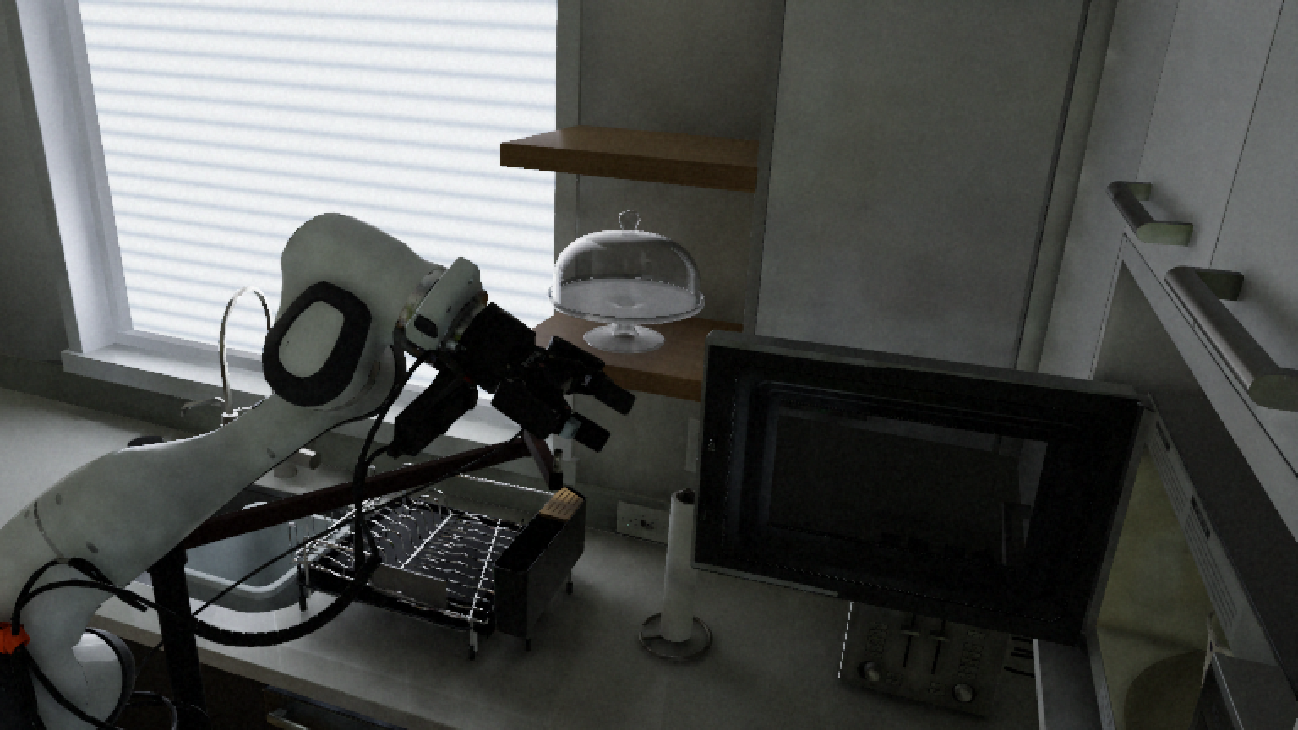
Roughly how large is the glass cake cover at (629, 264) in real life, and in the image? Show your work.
True size ≈ 23.9 cm
Endpoints: (556, 264), (695, 264)
Size in the image = 695 − 556 = 139 px
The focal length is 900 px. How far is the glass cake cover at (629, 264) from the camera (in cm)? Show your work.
Depth = focal length × true size / size in the image = 900 × 23.9 / 139 = 154.7 cm
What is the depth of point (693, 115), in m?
1.654
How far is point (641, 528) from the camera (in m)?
1.970
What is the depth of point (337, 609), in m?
0.744
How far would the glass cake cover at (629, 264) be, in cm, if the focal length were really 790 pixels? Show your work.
Depth = focal length × true size / size in the image = 790 × 23.9 / 139 = 135.8 cm
